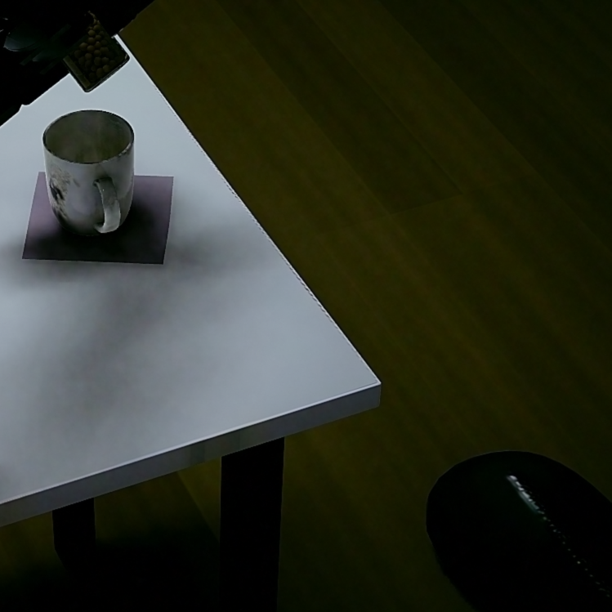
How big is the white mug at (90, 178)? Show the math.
Real size ≈ 10.6 cm
Opposite edges: (86, 110), (94, 235)
Size in pixels = √((94 - 86)² + (235 - 110)²) = 125 px
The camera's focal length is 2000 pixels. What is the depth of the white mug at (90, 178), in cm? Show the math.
Depth = focal length × real size / size in pixels = 2000 × 10.6 / 125 = 169.6 cm
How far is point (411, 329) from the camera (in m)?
2.680
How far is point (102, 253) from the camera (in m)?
1.682
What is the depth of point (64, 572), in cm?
238.4
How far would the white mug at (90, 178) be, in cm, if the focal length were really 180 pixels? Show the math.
Depth = focal length × real size / size in pixels = 180 × 10.6 / 125 = 15.3 cm
